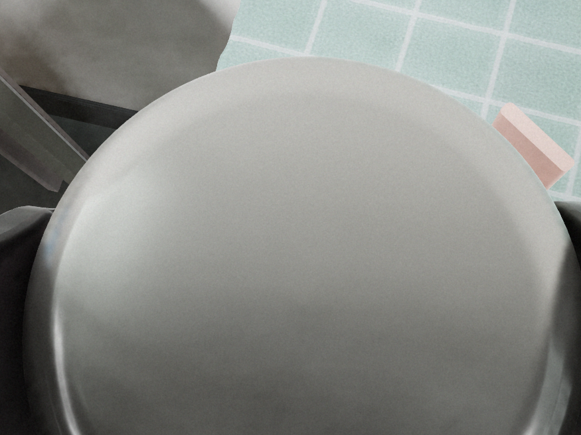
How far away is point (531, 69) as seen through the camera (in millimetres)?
331

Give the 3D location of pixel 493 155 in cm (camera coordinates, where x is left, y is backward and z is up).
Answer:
(-2.1, -6.8, 0.7)

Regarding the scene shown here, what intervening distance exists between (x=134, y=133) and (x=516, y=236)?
0.04 meters

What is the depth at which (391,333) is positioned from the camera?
0.208 ft

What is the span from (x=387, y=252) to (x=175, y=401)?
2.5 centimetres

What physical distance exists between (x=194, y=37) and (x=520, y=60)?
53.7 cm

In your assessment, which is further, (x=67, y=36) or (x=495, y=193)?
(x=67, y=36)

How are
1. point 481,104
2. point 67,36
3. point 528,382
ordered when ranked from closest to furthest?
point 528,382, point 481,104, point 67,36

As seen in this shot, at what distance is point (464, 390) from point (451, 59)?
0.982 ft

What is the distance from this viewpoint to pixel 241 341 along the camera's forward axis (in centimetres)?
6.4

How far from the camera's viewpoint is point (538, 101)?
0.33m

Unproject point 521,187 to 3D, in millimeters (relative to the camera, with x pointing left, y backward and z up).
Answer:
(-24, -67, 3)

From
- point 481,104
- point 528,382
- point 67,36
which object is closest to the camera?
point 528,382

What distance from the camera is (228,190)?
6.8cm

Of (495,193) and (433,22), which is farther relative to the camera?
(433,22)

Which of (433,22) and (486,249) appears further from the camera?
(433,22)

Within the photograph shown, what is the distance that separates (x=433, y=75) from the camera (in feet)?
1.10

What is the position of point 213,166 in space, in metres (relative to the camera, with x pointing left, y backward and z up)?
(0.008, -0.069, 0.005)

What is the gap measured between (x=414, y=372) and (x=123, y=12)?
0.80 metres

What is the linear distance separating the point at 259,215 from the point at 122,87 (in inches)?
39.70

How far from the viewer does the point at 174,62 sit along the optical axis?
2.886 feet

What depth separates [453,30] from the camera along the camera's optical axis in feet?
1.12

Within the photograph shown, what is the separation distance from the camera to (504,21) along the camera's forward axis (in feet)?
1.11
